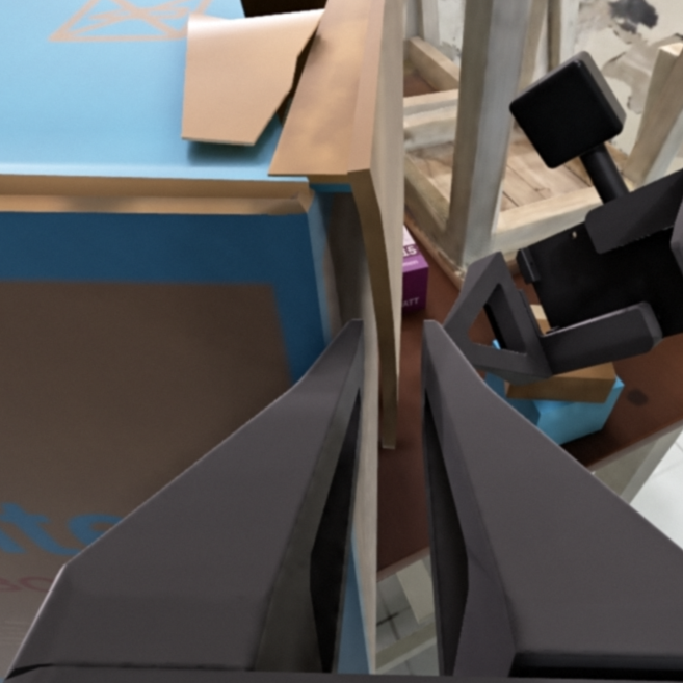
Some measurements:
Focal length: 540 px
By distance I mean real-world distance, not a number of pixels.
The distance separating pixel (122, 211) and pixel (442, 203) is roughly 62.5 cm.
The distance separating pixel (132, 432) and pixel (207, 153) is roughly 7.1 cm.
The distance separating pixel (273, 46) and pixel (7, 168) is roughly 5.6 cm.
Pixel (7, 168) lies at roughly 8.9 cm from the camera.
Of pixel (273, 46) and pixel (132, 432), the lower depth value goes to pixel (273, 46).
